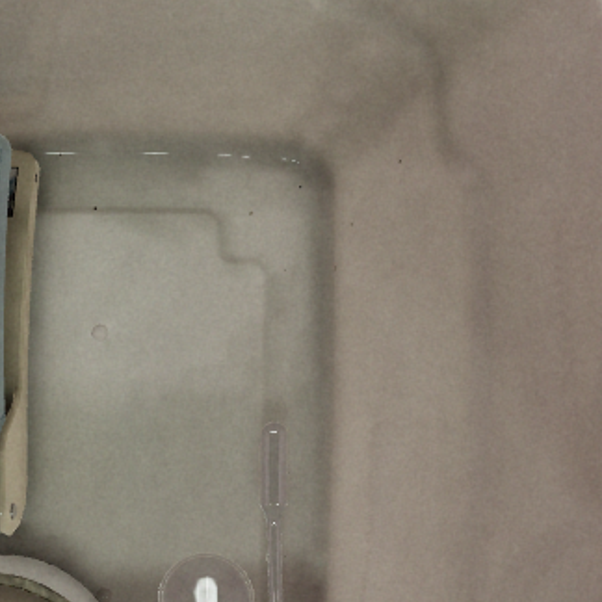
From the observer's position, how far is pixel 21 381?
217 millimetres

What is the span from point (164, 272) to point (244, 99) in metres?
0.08

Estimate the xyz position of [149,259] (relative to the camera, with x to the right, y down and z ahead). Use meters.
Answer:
(-0.061, -0.018, 0.245)

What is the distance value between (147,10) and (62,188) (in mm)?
107

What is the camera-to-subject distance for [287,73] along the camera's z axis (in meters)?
0.20

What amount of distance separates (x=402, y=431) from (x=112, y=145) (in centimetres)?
16.5

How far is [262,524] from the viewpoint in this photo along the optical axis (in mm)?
244

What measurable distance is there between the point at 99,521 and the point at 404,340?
14.5 cm

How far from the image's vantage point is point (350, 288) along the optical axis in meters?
0.23

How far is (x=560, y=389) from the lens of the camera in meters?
0.11

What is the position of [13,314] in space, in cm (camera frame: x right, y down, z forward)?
(-11.0, 0.3, 21.9)

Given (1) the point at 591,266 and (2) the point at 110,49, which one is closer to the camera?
(1) the point at 591,266

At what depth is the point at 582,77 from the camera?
4.28 inches

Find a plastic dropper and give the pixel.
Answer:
(272, 463)

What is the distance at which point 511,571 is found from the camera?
12.2 cm

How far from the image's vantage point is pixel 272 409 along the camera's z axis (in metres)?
0.25
